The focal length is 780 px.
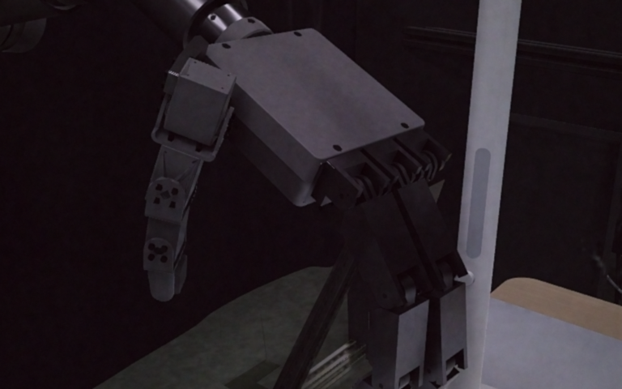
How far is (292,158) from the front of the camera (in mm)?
403

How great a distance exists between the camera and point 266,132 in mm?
412

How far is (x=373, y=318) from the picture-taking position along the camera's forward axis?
399 mm

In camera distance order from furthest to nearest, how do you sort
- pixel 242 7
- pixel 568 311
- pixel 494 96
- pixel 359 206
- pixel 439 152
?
pixel 568 311, pixel 242 7, pixel 439 152, pixel 494 96, pixel 359 206

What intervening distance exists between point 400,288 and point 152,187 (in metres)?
0.142

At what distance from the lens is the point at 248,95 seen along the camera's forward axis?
41.4 centimetres

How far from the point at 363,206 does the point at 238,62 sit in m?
0.112

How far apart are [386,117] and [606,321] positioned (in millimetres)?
395

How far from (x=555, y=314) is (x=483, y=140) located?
1.191ft

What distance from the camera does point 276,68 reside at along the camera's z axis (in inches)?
17.45

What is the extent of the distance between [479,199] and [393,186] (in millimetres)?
57

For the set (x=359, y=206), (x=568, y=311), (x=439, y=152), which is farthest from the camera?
(x=568, y=311)

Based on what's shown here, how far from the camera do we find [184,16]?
18.48 inches

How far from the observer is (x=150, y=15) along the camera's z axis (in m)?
0.494

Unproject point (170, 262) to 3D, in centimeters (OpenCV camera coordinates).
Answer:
(-8.0, 3.9, 44.6)

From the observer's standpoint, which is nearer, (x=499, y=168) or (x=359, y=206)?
(x=359, y=206)

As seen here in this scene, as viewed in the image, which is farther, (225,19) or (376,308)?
(225,19)

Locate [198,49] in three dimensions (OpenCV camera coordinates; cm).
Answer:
(-6.0, -7.7, 41.6)

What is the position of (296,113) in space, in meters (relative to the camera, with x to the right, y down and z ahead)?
(-0.008, -0.043, 0.416)

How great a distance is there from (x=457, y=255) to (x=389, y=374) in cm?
7.3

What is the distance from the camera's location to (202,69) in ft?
1.317

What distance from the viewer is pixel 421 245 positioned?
0.406 metres

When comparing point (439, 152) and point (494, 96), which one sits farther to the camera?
point (439, 152)
